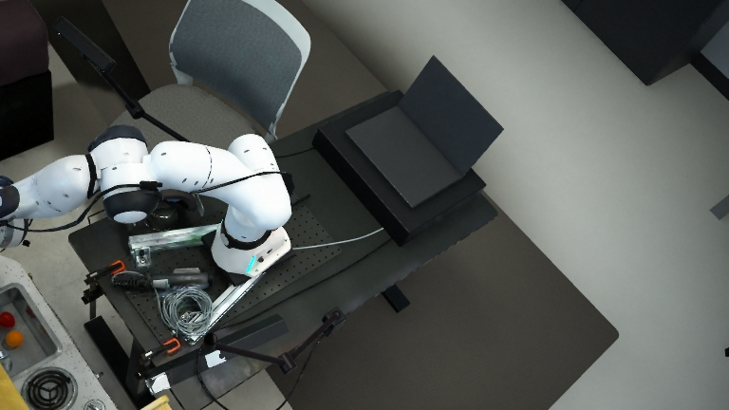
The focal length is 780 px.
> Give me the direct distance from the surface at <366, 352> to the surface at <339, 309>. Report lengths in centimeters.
Roughly 82 centimeters in a straight line.
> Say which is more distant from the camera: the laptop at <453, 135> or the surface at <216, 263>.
The laptop at <453, 135> is the more distant one.
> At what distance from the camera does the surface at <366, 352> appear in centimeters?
295 centimeters, roughly.
